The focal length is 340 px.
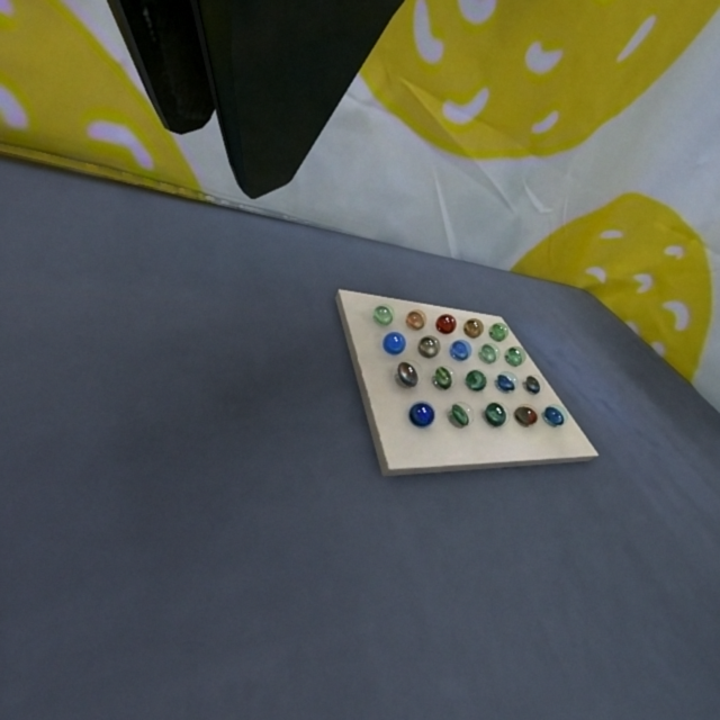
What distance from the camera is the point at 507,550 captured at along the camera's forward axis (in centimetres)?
14.7

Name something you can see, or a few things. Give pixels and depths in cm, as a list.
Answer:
- dark green marble [459,412]: 17.1 cm
- royal blue marble [420,417]: 16.0 cm

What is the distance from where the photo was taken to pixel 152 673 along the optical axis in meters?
0.087

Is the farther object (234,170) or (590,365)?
(590,365)

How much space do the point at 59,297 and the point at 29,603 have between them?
0.399 ft

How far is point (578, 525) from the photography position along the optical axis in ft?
0.559

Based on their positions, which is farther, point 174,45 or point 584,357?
point 584,357

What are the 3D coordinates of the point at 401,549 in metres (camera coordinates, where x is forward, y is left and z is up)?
(0.131, -0.016, -0.074)

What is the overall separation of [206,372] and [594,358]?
1.072 ft

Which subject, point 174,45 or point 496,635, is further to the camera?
point 496,635

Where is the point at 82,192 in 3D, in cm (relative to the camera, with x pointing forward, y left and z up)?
(20.5, 17.0, 10.2)

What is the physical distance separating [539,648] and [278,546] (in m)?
0.105

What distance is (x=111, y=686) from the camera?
3.27 inches

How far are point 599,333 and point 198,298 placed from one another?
0.381m

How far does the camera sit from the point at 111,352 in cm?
14.2

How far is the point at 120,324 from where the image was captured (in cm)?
15.3

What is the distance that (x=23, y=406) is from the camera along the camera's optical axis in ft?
0.383

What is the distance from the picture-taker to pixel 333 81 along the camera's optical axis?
68 mm
